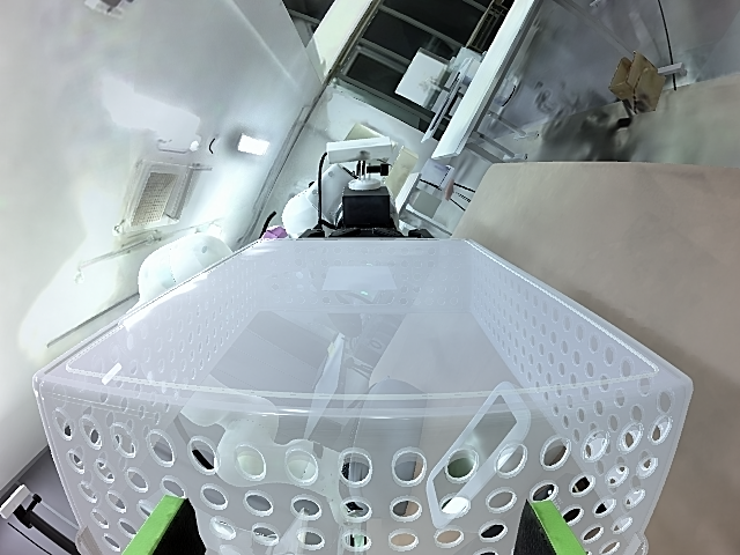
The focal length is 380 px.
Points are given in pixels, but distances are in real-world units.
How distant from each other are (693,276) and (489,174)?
618mm

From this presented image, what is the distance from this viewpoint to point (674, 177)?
24.3cm

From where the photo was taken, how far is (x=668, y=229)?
23.5cm

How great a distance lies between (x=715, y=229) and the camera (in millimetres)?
186

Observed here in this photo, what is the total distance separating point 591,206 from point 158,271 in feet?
2.161

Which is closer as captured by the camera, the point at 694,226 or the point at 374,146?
the point at 694,226

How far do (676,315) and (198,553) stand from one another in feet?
0.955

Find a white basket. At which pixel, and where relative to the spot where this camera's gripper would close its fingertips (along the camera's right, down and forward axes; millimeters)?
(346, 356), offset (-3, -42, 15)

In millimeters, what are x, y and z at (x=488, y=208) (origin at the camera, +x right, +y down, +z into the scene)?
(225, -131, 684)

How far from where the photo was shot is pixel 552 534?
0.206ft

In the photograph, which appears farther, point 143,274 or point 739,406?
point 143,274

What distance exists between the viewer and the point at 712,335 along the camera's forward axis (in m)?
0.163

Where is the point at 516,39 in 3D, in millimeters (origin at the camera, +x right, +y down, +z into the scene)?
(574, -933, 1199)

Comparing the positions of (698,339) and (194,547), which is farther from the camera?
(698,339)

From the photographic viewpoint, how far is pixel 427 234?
1.350 ft

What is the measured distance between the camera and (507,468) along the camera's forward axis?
9.75 inches

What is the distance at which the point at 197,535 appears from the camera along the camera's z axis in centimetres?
7.6

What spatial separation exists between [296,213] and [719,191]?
51.7cm
